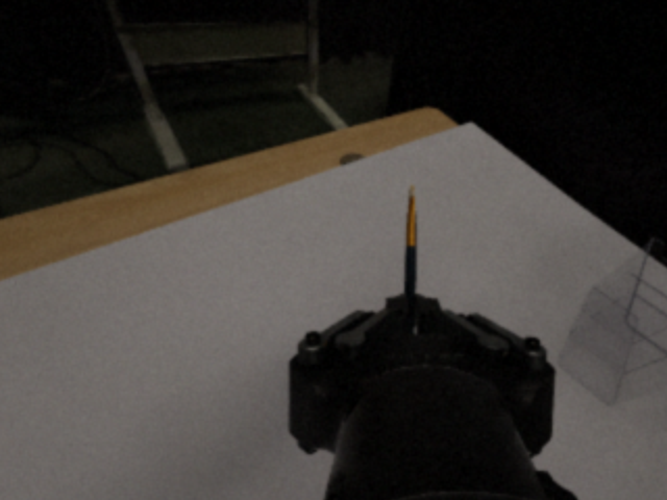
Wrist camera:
Prompt: Checking: how far is the spot at pixel (595, 76) from my camera right now (meters)? Number only.
Response: 0.95

Prompt: the depth at the spot at pixel (153, 36) (meters)? Number only.
Response: 1.34

Prompt: What is the direct line distance between the spot at pixel (497, 115) and the spot at pixel (561, 167) (meters)? Number only.
Response: 0.41

Prompt: What depth would a depth sensor at the camera report for the spot at pixel (497, 115) (meters)? Number only.
Response: 1.38

